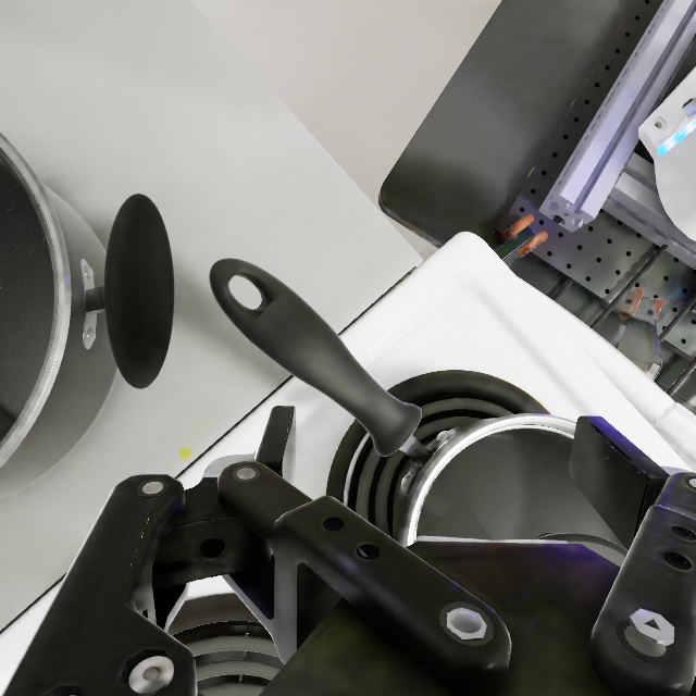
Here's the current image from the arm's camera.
EE-frame vertical error the saucepan seen at column 283, row 308 - 0.7 in up
EE-frame vertical error the spot at column 384, row 198 - 2.5 in up
EE-frame vertical error the spot at column 146, row 330 - 0.4 in up
EE-frame vertical error the spot at column 102, row 4 - 7.9 in up
side shift to align with the saucepan seen at column 283, row 308 - 2.3 in to the left
sideways alignment to the spot at column 102, row 4 - 8.0 in to the left
L/R of the spot at column 146, row 330 w.r.t. gripper - left
depth reading for the saucepan seen at column 283, row 308 - 9.7 in
